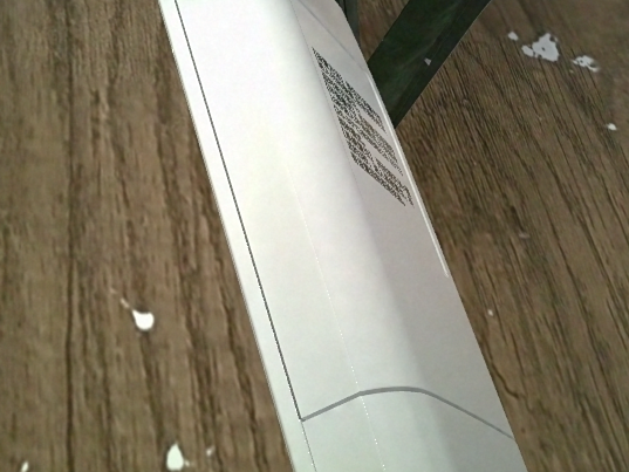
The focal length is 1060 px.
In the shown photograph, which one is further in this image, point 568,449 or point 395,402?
point 568,449

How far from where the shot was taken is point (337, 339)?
12.4 centimetres

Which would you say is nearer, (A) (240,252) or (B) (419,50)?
(A) (240,252)

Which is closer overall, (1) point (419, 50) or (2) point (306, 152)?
(2) point (306, 152)

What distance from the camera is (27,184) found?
24.4 cm

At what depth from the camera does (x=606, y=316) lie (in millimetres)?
278

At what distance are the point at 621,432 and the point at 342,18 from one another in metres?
0.129

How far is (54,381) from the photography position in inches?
8.62

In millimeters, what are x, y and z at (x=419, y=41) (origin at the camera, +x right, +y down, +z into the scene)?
(20, -36, 199)

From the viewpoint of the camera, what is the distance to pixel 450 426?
129 mm

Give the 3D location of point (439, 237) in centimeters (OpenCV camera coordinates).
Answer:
(3.2, 0.0, 27.5)

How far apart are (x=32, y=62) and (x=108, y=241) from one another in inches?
2.18

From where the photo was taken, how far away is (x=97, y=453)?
213 mm

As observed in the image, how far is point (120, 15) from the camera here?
0.282m

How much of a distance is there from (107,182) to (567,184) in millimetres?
130

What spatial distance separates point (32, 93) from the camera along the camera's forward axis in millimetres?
259

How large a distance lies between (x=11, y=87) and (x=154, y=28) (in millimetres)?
45
